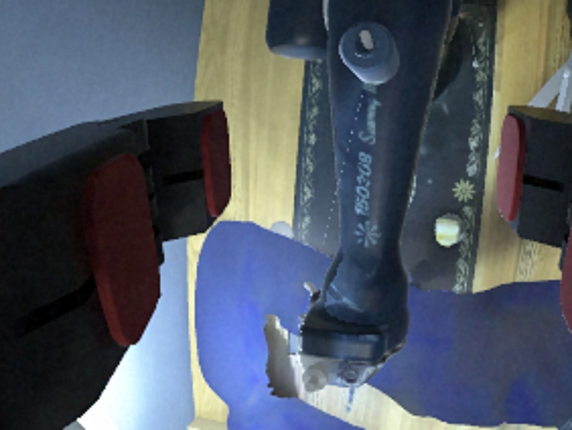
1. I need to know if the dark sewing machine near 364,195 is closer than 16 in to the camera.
yep
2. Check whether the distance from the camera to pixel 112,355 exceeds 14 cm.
nope
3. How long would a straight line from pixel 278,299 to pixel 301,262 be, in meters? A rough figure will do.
~0.04 m
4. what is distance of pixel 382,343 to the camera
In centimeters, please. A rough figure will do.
Roughly 24 cm from the viewpoint.
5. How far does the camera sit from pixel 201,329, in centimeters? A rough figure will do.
Maybe 49 cm.
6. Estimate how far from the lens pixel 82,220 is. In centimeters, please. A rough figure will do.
Somewhere near 7 cm.
